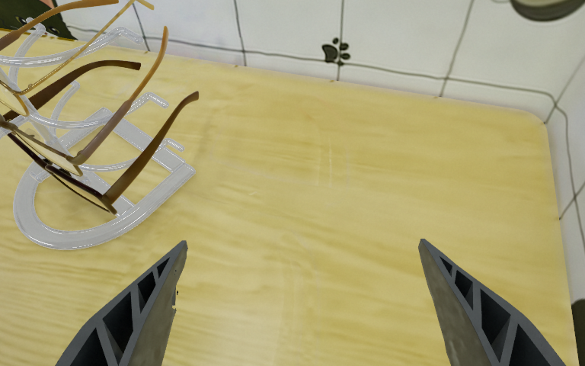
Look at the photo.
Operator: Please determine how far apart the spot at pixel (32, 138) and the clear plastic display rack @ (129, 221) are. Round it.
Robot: 11 centimeters
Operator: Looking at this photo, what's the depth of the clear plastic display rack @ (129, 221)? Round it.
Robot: 36 centimeters
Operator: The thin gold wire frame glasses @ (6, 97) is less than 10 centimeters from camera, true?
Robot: no
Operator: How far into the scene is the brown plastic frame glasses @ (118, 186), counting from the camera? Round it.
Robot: 32 centimeters
